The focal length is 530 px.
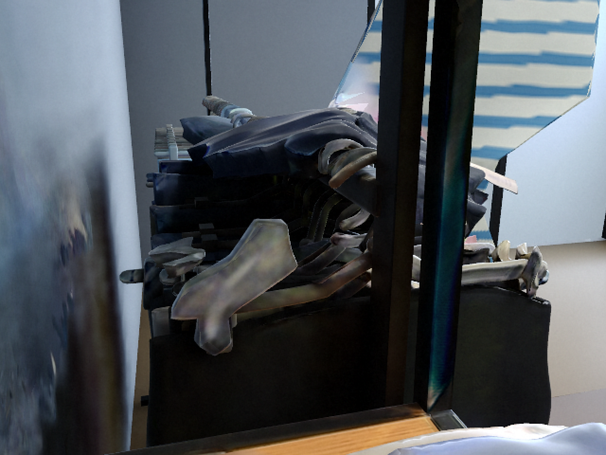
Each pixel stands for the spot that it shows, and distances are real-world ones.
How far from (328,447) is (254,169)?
0.274 m

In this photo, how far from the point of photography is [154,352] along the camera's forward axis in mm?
385

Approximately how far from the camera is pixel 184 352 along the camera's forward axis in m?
0.384

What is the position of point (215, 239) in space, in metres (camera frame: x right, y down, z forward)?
(-0.095, 0.013, 0.577)

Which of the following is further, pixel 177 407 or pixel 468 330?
pixel 468 330

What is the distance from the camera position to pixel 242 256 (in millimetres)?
362

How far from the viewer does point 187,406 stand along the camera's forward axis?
397 mm

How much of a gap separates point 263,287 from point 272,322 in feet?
0.121

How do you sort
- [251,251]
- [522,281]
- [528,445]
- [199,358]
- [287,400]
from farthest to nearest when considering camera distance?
[522,281]
[287,400]
[199,358]
[251,251]
[528,445]

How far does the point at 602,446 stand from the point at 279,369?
9.25 inches

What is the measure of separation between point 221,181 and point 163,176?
0.078 m

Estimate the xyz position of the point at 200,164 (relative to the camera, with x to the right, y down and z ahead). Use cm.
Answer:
(-13.9, -8.5, 72.1)

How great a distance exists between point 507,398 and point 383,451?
0.230 meters

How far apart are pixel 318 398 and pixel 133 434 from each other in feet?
5.142

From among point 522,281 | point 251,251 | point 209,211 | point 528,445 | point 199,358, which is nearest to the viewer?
point 528,445

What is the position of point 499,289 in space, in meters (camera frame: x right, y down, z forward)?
(0.162, 0.051, 0.437)

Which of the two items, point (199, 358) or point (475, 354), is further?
point (475, 354)

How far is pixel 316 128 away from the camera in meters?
0.473

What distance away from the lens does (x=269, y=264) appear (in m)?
0.368

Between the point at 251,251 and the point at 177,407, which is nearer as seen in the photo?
the point at 251,251

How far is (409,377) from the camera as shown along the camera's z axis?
1.432ft

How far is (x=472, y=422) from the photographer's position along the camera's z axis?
1.522ft

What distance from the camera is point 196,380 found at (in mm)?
392
